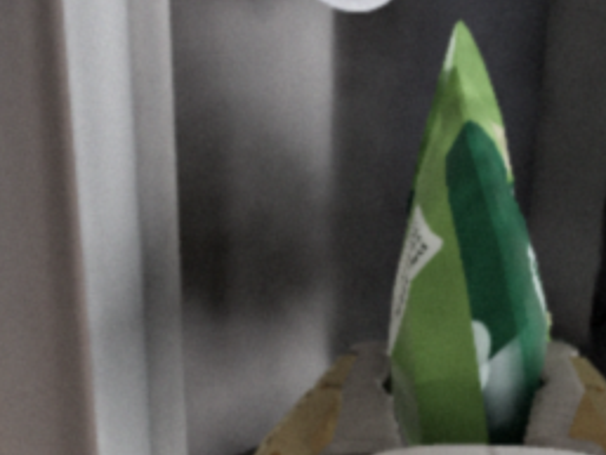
Input: Looking at this photo, what's the depth of the green chip bag at pixel x=475, y=317? Round it. Spell it out.
Output: Fourteen centimetres.
Input: What's the camera's distance to the spot at pixel x=413, y=258? Round it. Spell it out.
Output: Seventeen centimetres.
Input: which is nearer, the spot at pixel x=524, y=333 or the spot at pixel x=458, y=449
Output: The spot at pixel x=458, y=449.
Input: Let me know the depth of the spot at pixel x=404, y=335. Round it. Spell it out.
Output: Seventeen centimetres.
Input: the camera and the spot at pixel x=451, y=345 more than 32 centimetres apart?
Output: No.
Input: Checking: how far is the spot at pixel x=225, y=152 from my camera right now? Round it. Spell it out.
Output: Thirty-two centimetres.
Input: What's the depth of the spot at pixel x=218, y=373 in this frame? Round it. Spell it out.
Output: Thirty-four centimetres.
Input: Please give distance of the spot at pixel x=458, y=449 from the green chip bag at pixel x=475, y=317. Round it. Spell it out.
Output: Six centimetres.
